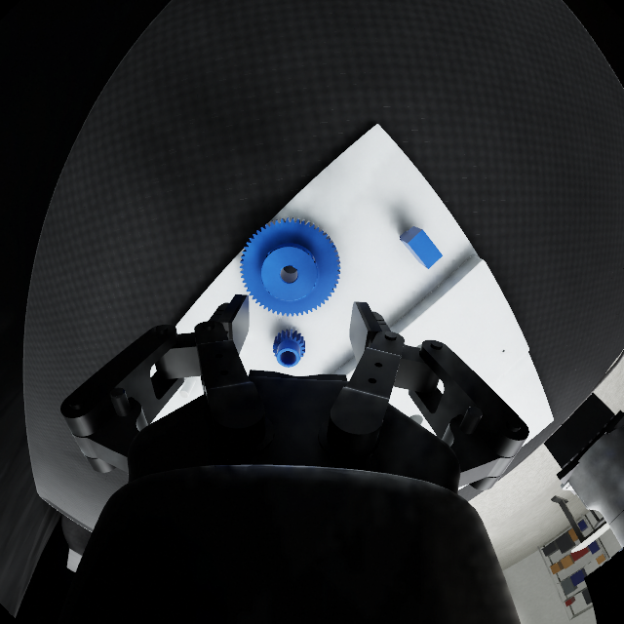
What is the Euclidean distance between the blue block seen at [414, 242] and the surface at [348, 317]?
They're about 0.071 m apart.
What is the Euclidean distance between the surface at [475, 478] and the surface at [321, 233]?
They're about 0.147 m apart.
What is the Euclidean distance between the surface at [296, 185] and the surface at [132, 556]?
They're about 0.187 m apart.
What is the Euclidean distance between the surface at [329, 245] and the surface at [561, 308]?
They're about 0.234 m apart.
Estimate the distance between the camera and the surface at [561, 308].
Estimated at 0.211 m.
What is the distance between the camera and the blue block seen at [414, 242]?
The depth is 0.157 m.
